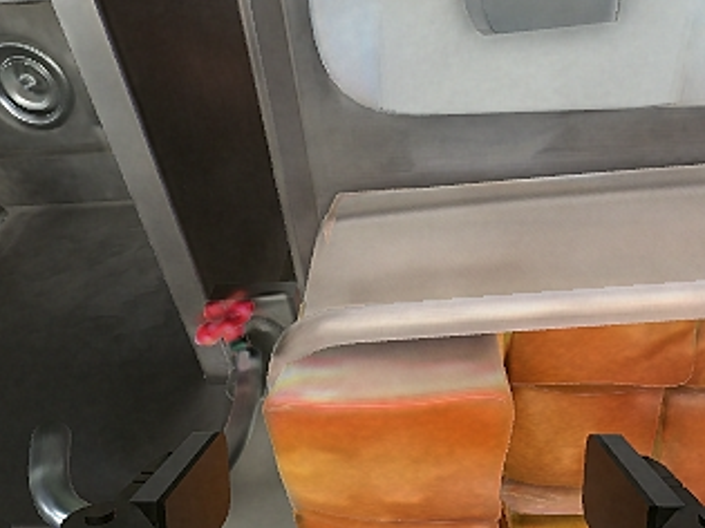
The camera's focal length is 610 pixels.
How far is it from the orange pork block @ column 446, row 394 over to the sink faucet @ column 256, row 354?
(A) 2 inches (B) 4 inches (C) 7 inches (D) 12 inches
D
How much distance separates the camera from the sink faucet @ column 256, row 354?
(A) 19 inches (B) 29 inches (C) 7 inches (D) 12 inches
A
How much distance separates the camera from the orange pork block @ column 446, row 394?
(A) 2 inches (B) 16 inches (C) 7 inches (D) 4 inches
C
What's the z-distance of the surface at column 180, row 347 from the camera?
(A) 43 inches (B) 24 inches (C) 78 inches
B
